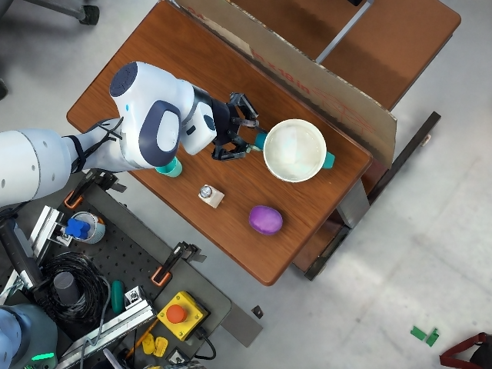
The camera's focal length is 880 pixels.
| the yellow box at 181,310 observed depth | 1.77 m |
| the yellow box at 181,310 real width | 0.11 m |
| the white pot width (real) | 0.13 m |
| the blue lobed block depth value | 1.84 m |
